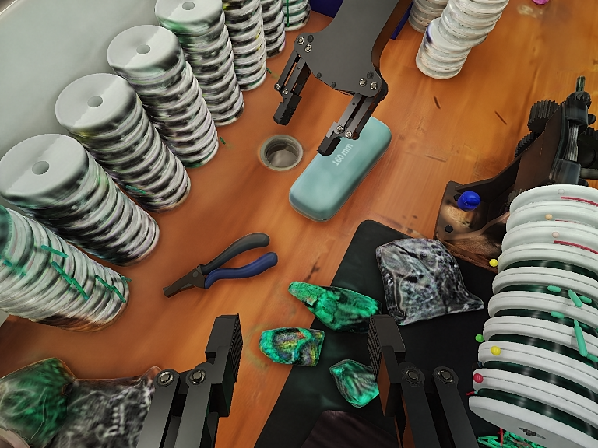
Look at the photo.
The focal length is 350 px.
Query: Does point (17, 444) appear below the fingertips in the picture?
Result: Yes.
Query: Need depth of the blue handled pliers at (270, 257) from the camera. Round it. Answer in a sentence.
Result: From where the picture was taken, the blue handled pliers at (270, 257) are about 15 inches away.
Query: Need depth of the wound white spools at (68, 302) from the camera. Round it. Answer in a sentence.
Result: From where the picture was taken, the wound white spools at (68, 302) are about 12 inches away.
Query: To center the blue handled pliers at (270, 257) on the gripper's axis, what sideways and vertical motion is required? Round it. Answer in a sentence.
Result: To center the blue handled pliers at (270, 257) on the tool axis, the gripper moves 1 inch to the left and 5 inches down.
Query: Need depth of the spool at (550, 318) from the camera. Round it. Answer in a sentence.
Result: From where the picture was taken, the spool at (550, 318) is about 8 inches away.
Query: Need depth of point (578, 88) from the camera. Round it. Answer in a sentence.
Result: From where the picture was taken, point (578, 88) is about 12 inches away.
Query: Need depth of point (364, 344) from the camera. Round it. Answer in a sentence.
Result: From where the picture was taken, point (364, 344) is about 14 inches away.
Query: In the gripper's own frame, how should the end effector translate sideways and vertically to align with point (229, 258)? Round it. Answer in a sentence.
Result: To center point (229, 258) on the tool axis, the gripper moves 3 inches to the left and 5 inches down.
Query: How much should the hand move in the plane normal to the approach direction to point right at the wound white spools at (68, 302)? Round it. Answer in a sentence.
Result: Aligning the claw with the wound white spools at (68, 302) in gripper coordinates takes 8 inches to the left and 4 inches down.
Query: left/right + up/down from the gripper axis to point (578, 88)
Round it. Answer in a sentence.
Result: The in-plane displacement from the gripper axis to point (578, 88) amounts to 9 inches to the right and 2 inches up.
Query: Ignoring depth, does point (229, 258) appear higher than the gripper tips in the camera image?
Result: Yes.
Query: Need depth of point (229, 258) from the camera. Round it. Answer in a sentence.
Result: From where the picture was taken, point (229, 258) is about 16 inches away.
